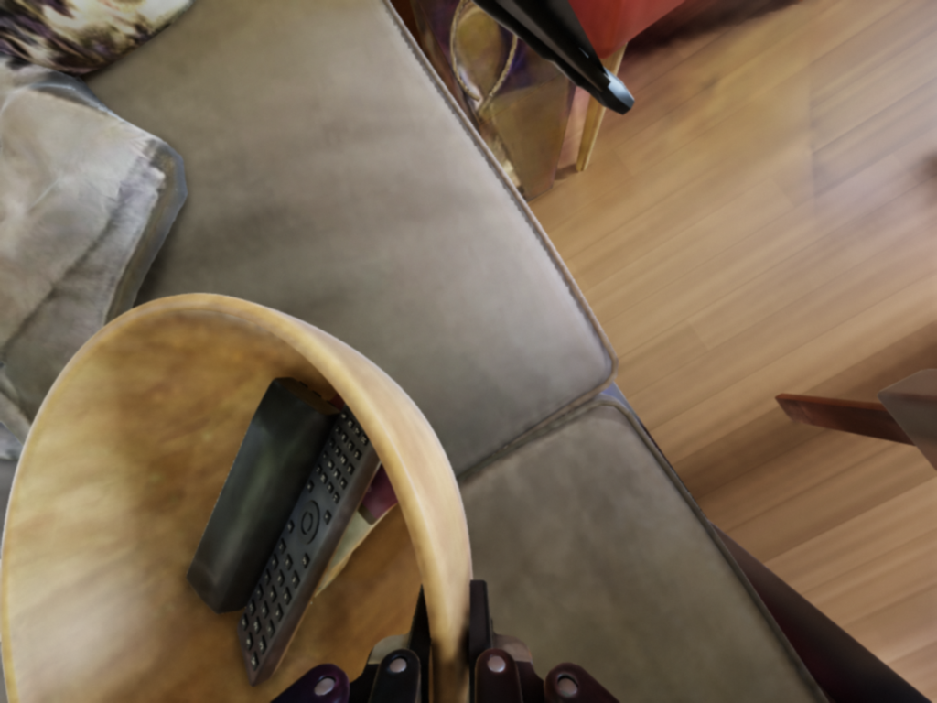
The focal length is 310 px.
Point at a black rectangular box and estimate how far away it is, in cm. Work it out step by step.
Pixel: (251, 527)
Opposite edges: (205, 603), (309, 389)
Size in pixels = √((309 - 205)² + (603 - 389)²) = 238 px
Physical size ≈ 16.1 cm
Distance = focal length × physical size / size in pixels = 310 × 16.1 / 238 = 21.0 cm
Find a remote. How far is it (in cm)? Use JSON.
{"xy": [351, 462], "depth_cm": 19.0}
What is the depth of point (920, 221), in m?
0.632
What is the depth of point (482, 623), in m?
0.106
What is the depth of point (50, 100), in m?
0.285
